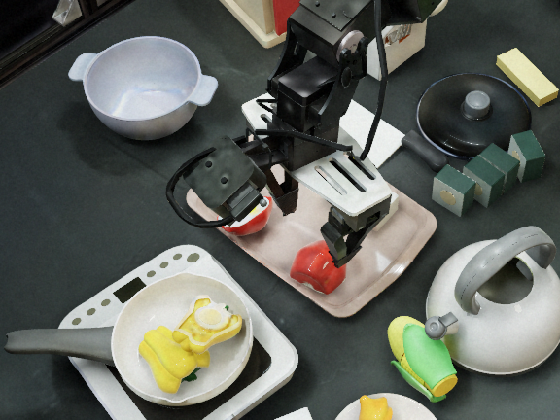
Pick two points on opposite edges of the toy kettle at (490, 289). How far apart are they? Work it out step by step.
Actual span ≈ 12.0 cm
Edge pixels: (481, 241), (507, 376)
Apparent span = √((507 - 481)² + (376 - 241)²) = 137 px
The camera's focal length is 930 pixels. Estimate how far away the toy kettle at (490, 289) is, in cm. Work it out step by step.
Depth = focal length · actual span / apparent span = 930 · 12.0 / 137 = 81.5 cm
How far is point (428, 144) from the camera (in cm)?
95.6
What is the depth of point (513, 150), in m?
0.940
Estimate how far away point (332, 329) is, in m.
0.849
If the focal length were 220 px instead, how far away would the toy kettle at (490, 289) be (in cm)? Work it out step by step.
Depth = focal length · actual span / apparent span = 220 · 12.0 / 137 = 19.3 cm
